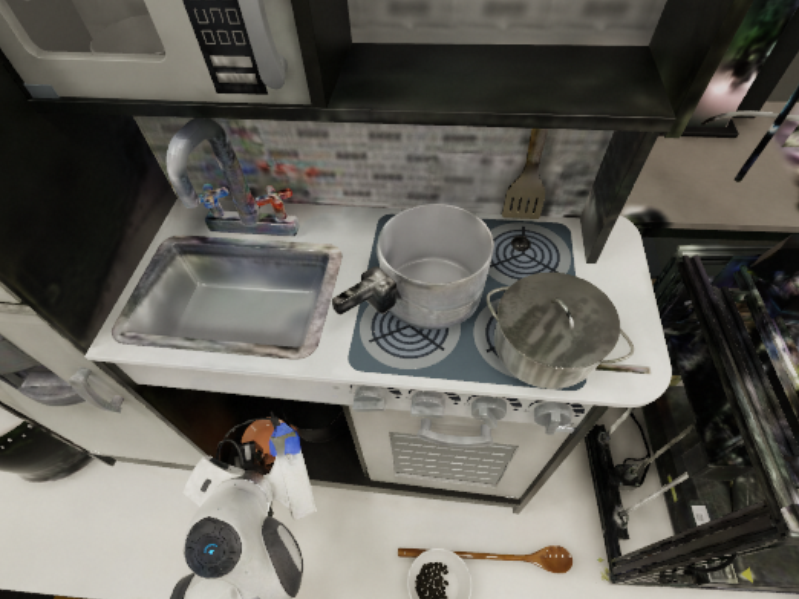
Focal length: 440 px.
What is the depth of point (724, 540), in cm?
51.1
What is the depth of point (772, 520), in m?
0.439
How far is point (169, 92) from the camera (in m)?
0.402
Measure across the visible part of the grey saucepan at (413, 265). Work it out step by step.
Real span ~ 13.5 cm
Edges: (404, 323), (424, 205)
Apparent span = sqrt((424 - 404)**2 + (323 - 205)**2) = 120 px
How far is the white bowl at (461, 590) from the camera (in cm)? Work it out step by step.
Real span ~ 11.7 cm
Edges: (407, 584), (471, 584)
Apparent span = 471 - 407 = 64 px
Depth = focal length * real span / apparent span = 440 * 11.7 / 64 = 80.4 cm
